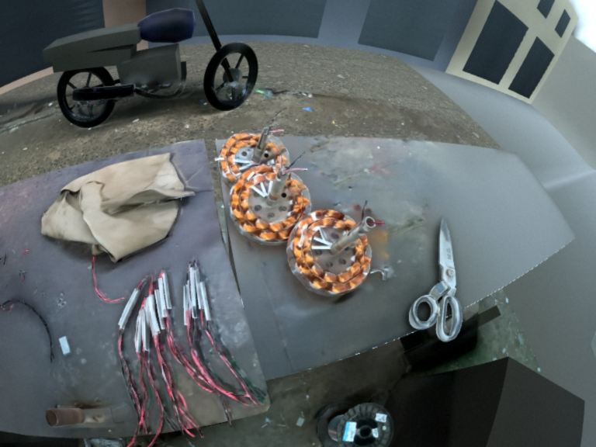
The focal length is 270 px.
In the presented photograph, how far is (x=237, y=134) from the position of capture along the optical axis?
0.437 m

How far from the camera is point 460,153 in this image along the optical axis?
0.702 m

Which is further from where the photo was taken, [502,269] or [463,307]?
[502,269]

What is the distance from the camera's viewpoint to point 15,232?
0.277 metres

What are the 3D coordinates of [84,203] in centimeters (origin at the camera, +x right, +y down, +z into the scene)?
(-29.1, -2.7, 29.3)

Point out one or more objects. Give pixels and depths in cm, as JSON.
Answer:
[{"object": "beige rag", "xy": [128, 213], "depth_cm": 31.5}, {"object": "steel shears", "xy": [443, 263], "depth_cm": 42.3}, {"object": "motor stator", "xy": [340, 270], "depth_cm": 35.8}]

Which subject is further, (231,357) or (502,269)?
(502,269)

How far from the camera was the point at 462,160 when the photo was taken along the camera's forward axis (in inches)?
26.72

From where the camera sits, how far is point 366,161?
570mm

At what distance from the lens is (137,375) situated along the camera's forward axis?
23.1 centimetres

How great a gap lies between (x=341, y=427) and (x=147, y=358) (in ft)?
2.002

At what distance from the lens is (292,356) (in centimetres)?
31.2

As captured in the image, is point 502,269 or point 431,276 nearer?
point 431,276

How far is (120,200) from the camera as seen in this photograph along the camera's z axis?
313 millimetres

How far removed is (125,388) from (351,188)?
478 millimetres

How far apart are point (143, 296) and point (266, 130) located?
0.896 ft

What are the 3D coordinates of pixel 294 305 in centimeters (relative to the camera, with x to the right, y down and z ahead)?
(-0.5, 11.0, 35.4)

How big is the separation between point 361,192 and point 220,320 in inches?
13.65
